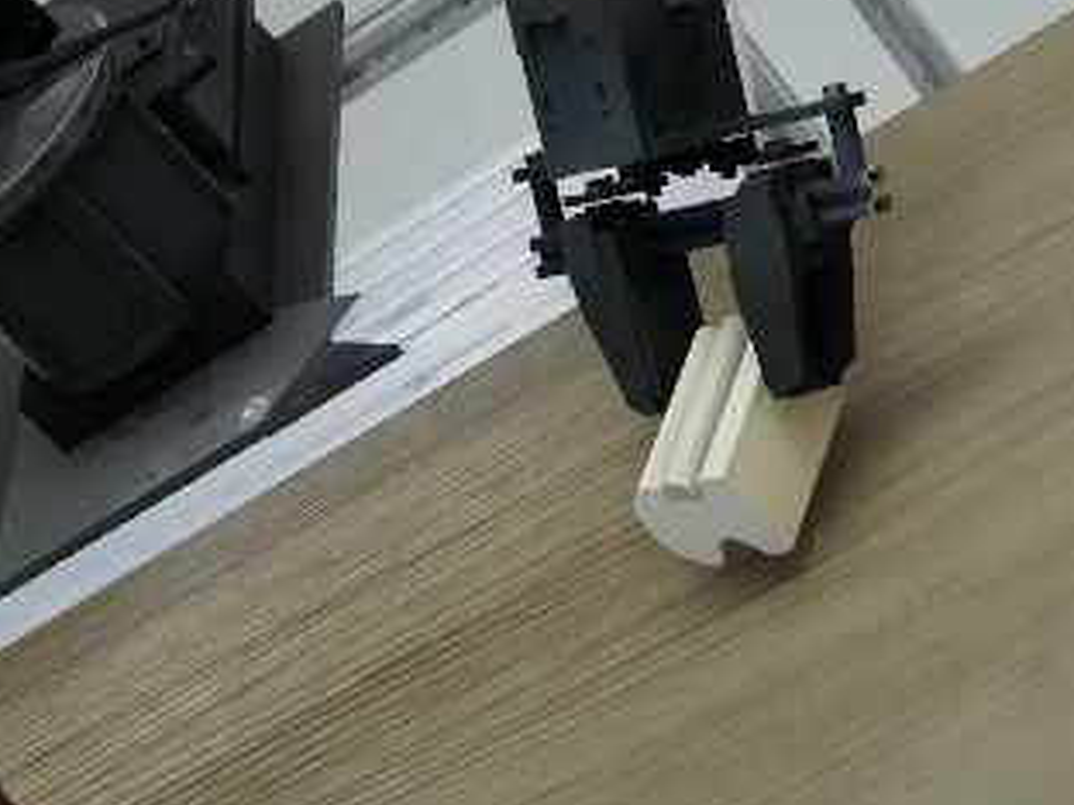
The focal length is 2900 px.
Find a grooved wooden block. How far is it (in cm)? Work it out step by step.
Location: (741, 483)
Endpoints: (701, 559), (764, 378)
Apparent size = sqrt((764 - 701)**2 + (559 - 378)**2) = 192 px
Real size ~ 4.6 cm
Distance from the camera = focal length * real size / apparent size = 2900 * 4.6 / 192 = 69.5 cm
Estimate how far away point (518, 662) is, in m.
0.71
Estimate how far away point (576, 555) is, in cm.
73.0
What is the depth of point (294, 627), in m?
0.79
